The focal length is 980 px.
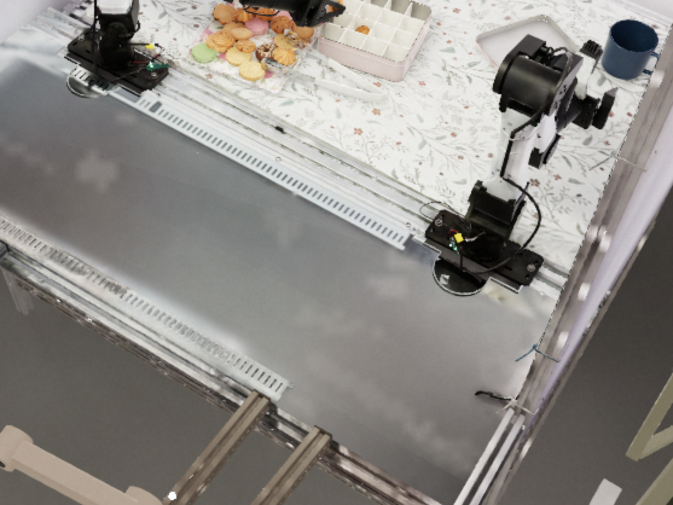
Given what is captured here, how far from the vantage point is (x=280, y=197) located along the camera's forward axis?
173.1cm

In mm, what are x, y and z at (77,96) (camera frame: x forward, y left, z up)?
(1903, 499, 302)

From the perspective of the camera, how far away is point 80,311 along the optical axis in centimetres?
157.5

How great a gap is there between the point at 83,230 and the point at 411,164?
0.592 metres

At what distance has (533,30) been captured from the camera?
6.665ft

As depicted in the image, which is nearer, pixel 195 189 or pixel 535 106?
pixel 535 106

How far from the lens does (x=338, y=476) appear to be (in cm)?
207.2

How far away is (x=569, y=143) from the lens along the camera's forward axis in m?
1.852

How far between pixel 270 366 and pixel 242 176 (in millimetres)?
388

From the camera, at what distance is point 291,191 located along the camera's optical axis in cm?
173.9

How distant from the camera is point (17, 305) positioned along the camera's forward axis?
242.8cm

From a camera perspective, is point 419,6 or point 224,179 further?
point 419,6

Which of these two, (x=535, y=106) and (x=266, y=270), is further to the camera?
(x=266, y=270)

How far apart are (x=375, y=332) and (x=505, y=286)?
0.244m

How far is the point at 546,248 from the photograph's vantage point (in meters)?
1.702

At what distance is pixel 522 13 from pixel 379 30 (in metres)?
0.331

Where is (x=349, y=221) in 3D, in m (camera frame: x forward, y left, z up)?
(1.707, -0.023, 0.054)
